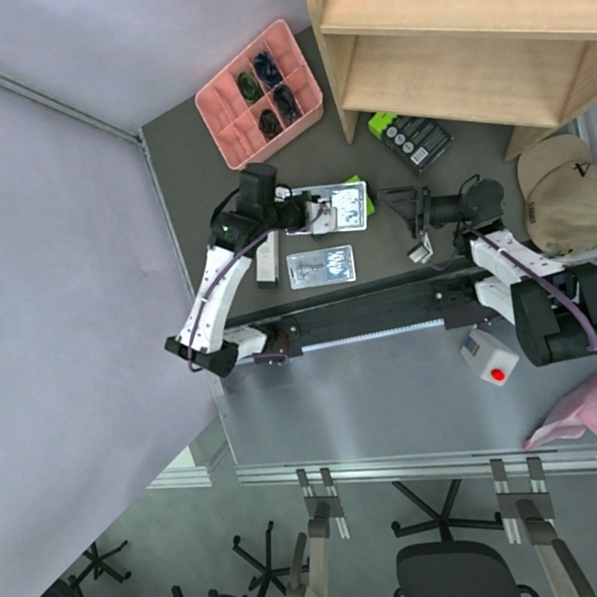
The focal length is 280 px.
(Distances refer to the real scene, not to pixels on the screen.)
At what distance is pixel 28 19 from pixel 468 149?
98.4 centimetres

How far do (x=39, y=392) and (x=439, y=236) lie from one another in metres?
1.000

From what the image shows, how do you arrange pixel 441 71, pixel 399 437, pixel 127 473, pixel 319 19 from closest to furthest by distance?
pixel 319 19 < pixel 441 71 < pixel 127 473 < pixel 399 437

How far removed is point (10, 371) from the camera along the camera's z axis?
1.773 ft

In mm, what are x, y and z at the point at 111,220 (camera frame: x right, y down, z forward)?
(-559, -233, 827)

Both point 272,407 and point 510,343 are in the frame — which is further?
point 272,407

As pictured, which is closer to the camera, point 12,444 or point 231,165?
point 12,444

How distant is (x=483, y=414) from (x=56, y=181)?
1307 mm

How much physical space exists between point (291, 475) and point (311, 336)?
1.753 feet

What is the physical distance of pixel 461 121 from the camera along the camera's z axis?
2.256ft

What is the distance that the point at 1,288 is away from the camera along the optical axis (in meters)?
0.558

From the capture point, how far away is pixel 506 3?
30.2 cm

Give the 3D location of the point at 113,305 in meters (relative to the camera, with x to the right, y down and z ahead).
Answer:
(-0.515, 0.021, 0.769)

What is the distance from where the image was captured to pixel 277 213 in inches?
21.08

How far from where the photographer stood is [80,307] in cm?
68.8

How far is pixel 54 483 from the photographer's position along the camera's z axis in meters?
0.562

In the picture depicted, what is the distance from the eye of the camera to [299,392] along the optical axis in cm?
93.9
